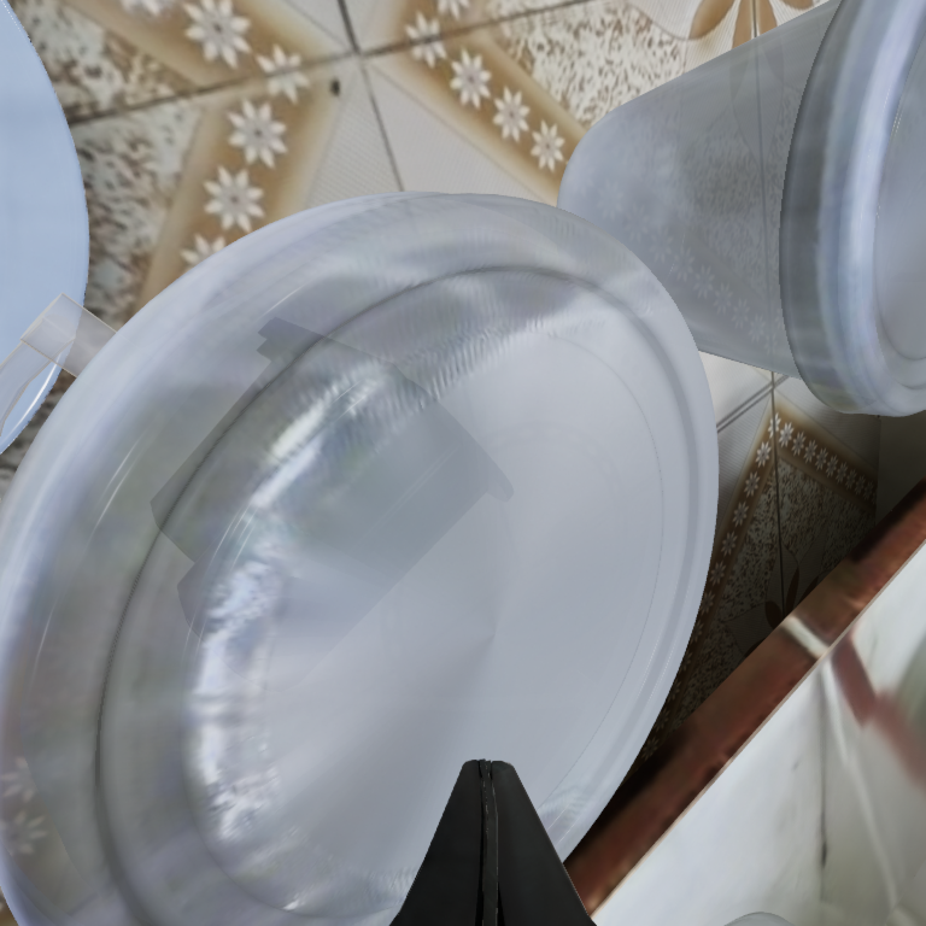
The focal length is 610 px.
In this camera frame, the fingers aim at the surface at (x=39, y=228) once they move up.
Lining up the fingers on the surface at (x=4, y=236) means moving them 13 centimetres left and 8 centimetres up.
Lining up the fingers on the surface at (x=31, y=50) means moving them 12 centimetres left and 13 centimetres up.
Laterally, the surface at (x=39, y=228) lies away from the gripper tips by 12 centimetres left.
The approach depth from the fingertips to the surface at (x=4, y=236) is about 11 centimetres.
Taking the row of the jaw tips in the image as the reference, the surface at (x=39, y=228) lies above it.
